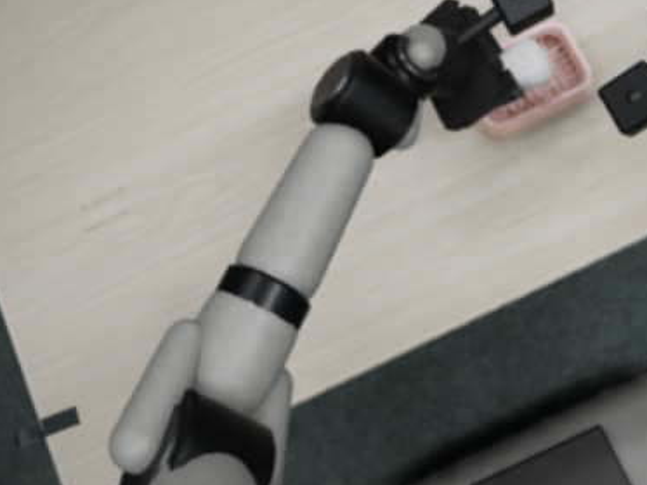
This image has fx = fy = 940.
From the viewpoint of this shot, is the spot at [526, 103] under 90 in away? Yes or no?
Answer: yes
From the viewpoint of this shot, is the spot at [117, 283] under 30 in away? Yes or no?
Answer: no
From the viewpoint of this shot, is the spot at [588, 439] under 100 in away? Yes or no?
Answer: yes
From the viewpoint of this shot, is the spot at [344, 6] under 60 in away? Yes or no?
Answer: yes
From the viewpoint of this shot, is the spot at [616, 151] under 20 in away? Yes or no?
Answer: no
